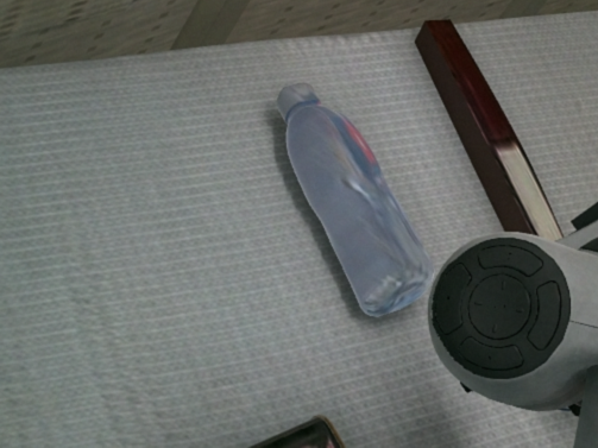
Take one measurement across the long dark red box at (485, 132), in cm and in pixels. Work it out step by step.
Physical span: about 4.1 cm
Endpoints: (462, 144), (508, 121)
Span in the image = sqrt((508 - 462)^2 + (144 - 121)^2) = 51 px
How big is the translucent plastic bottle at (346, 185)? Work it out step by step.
Physical span: about 16.8 cm
Endpoints: (305, 101), (406, 305)
Span in the image = sqrt((406 - 305)^2 + (305 - 101)^2) = 228 px
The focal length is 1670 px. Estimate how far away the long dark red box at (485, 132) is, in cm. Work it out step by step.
Depth = focal length * physical span / span in the image = 1670 * 4.1 / 51 = 134.3 cm
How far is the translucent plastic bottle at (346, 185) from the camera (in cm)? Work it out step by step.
Depth = focal length * physical span / span in the image = 1670 * 16.8 / 228 = 123.1 cm
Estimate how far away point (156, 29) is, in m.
1.367
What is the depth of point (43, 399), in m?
1.068
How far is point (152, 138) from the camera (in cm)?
121.2
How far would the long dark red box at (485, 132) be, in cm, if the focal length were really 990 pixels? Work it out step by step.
Depth = focal length * physical span / span in the image = 990 * 4.1 / 51 = 79.6 cm
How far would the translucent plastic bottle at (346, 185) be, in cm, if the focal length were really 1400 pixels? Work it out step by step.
Depth = focal length * physical span / span in the image = 1400 * 16.8 / 228 = 103.2 cm
